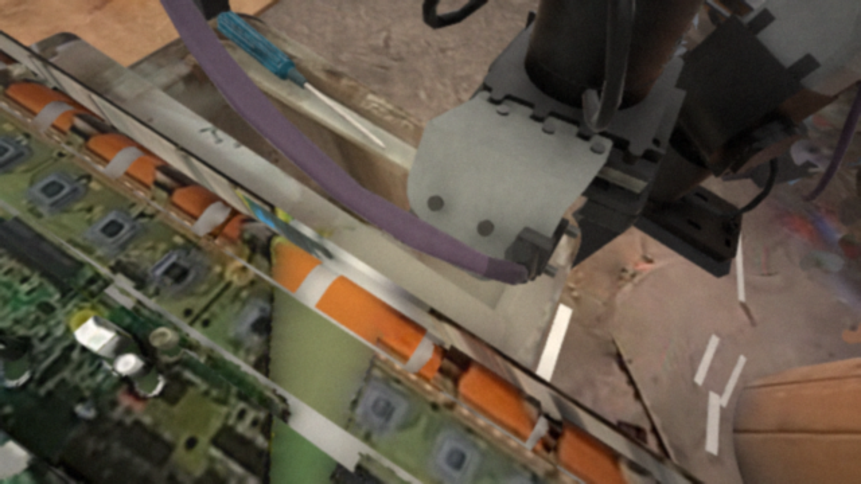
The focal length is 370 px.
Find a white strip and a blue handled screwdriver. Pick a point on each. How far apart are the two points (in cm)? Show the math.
White strip: at (713, 428), depth ≈ 56.0 cm
Blue handled screwdriver: at (233, 30), depth ≈ 32.8 cm
Offset in the image plane ≈ 76.5 cm
Depth offset = 56.0 − 32.8 = 23.2 cm
Straight-line distance = √(offset in the image plane² + depth offset²) = √(76.5² + 23.2²) = 79.9 cm
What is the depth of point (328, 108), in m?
0.33
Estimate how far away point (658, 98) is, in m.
0.16
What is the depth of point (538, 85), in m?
0.16
